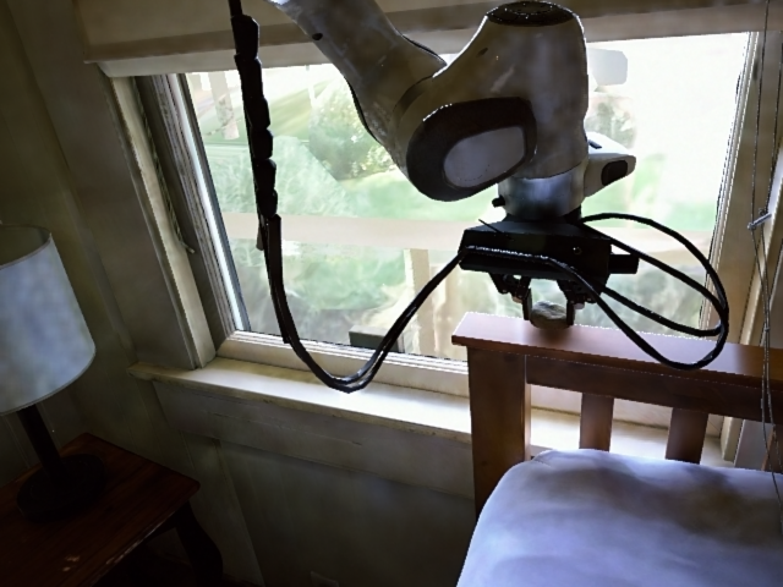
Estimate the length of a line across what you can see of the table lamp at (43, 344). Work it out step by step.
Physical span ≈ 52.6 cm
Opposite edges: (32, 225), (61, 519)
Span in the image = sqrt((61 - 32)^2 + (519 - 225)^2) = 295 px
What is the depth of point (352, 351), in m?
1.01
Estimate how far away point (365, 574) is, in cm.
121.7
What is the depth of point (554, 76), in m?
0.44
